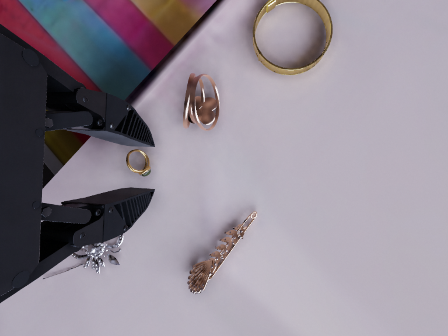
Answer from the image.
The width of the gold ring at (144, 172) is 2.5 cm.
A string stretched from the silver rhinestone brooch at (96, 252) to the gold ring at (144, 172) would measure 8.7 cm.
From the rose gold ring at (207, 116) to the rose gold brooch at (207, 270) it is 12.8 cm.
